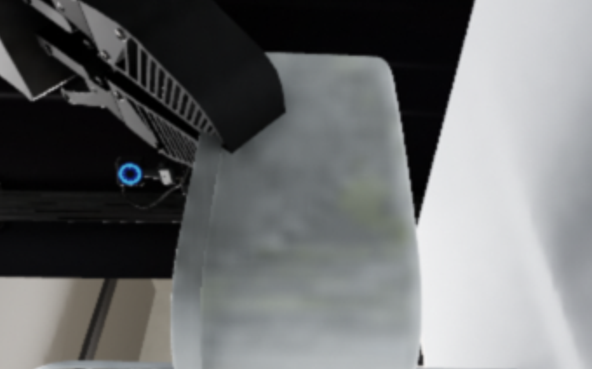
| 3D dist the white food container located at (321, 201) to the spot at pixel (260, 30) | 41.6 inches |
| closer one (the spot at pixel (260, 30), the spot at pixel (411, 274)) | The spot at pixel (411, 274) |
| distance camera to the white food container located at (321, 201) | 5.3 inches |
